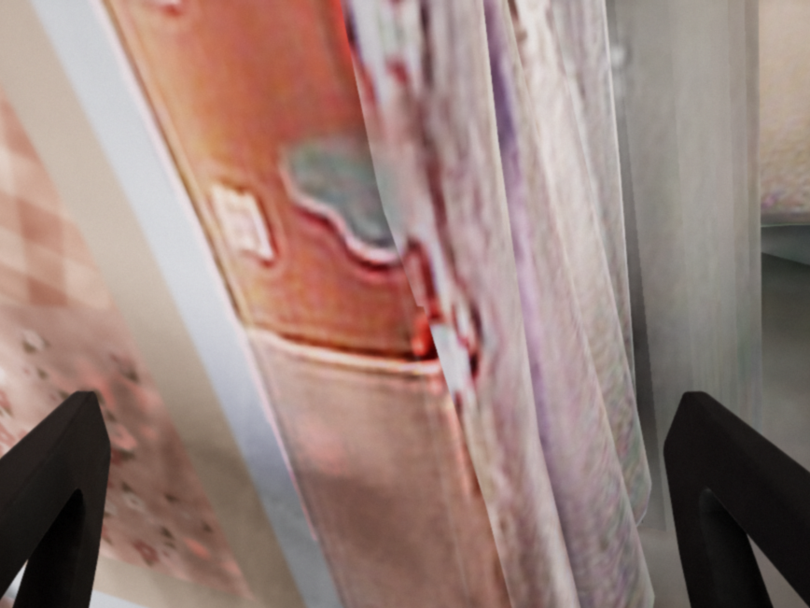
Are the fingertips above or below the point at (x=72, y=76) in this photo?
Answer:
below
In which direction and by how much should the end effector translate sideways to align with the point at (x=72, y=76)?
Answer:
left 4.2 cm
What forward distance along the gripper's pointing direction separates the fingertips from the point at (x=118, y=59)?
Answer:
1.2 cm
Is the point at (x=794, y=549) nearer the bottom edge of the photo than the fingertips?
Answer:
yes
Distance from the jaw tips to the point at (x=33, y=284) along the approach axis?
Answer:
2.7 cm
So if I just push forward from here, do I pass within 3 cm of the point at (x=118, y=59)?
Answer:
no
